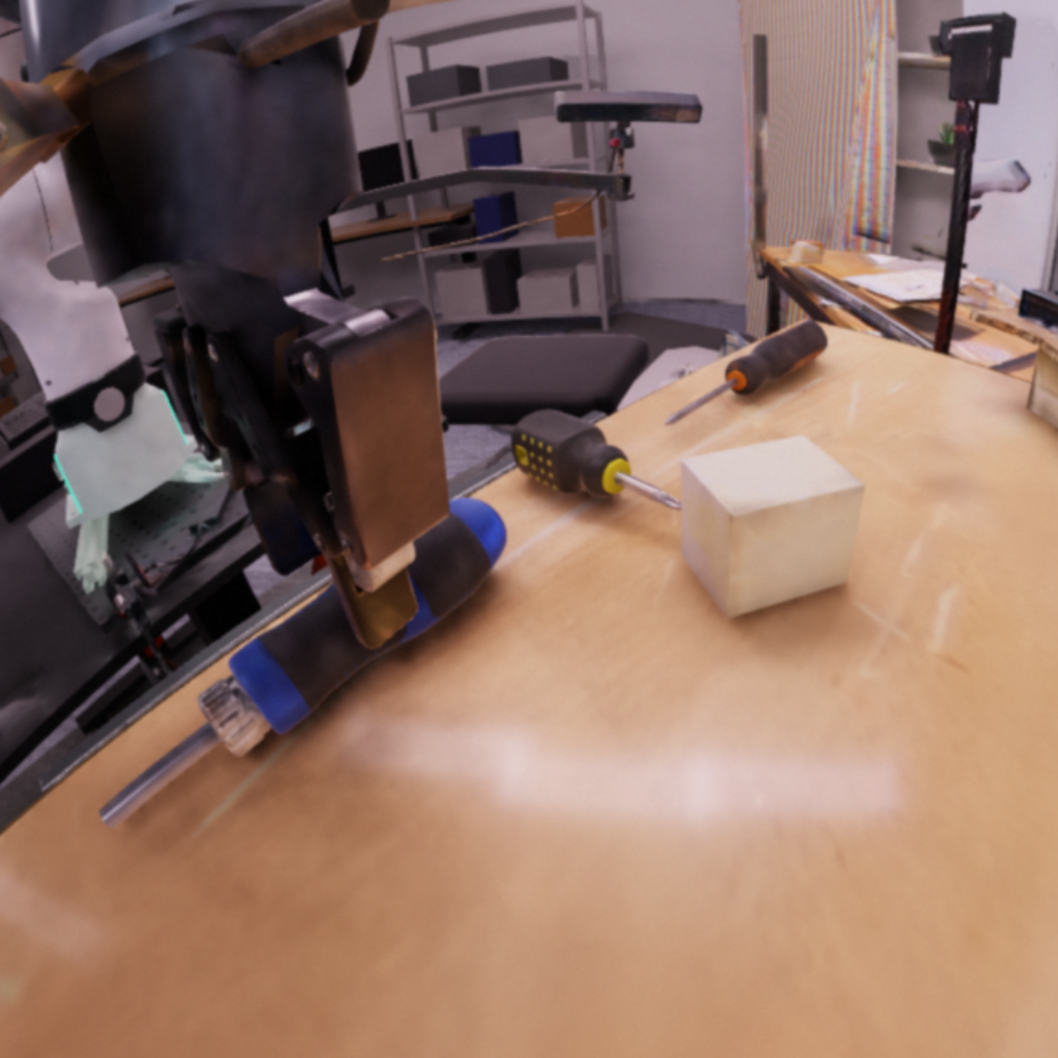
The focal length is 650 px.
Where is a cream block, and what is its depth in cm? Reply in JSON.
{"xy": [780, 532], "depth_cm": 21.0}
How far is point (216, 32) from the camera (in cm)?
7.5
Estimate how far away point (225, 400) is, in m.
0.159
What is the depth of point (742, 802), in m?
0.173
